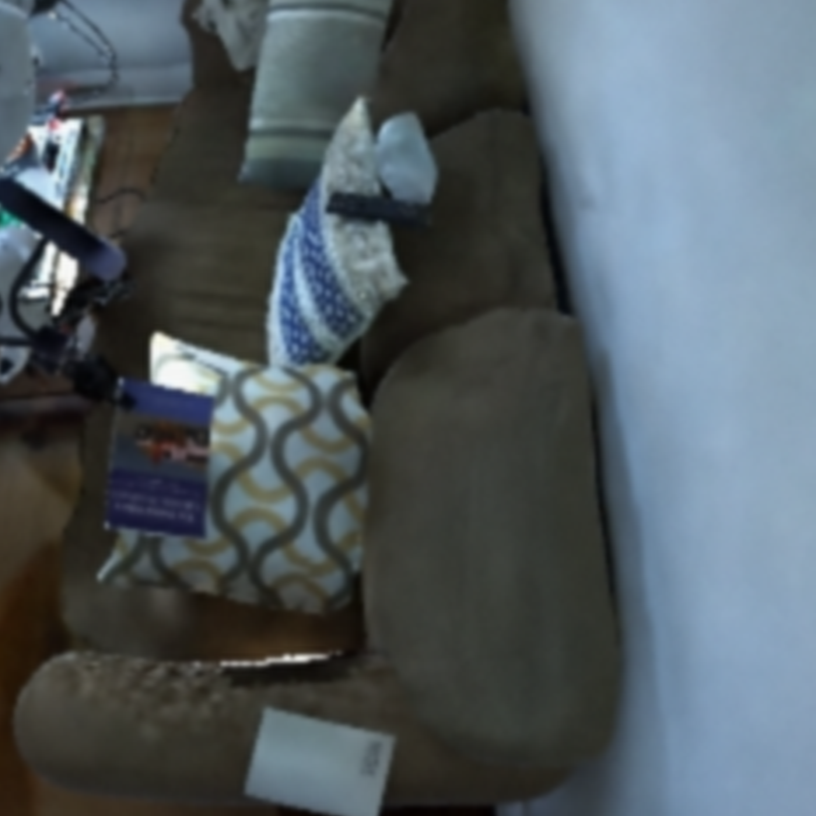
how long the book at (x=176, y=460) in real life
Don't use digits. twenty-three centimetres
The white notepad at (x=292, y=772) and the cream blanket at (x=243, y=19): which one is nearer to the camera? the white notepad
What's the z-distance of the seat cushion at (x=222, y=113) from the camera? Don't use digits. one hundred seventy-three centimetres
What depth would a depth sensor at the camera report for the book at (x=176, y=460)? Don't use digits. one hundred two centimetres
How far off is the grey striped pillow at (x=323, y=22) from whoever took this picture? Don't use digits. one hundred fifty-one centimetres
